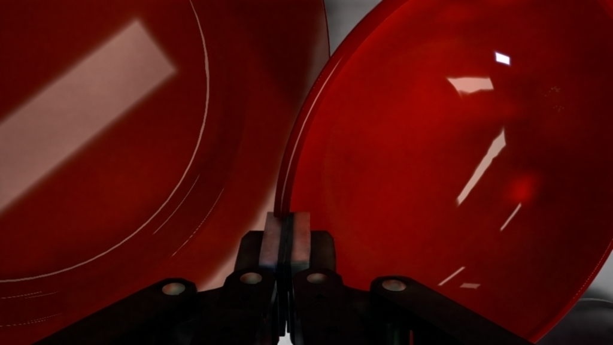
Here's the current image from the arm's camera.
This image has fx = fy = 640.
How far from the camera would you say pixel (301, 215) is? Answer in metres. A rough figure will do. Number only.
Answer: 0.19
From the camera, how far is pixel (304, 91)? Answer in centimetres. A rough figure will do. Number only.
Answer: 28
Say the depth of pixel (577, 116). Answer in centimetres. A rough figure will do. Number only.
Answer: 27
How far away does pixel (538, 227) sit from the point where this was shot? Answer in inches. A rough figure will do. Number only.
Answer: 11
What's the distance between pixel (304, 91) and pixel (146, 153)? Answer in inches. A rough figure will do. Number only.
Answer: 3
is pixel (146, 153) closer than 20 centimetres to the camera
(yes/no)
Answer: No
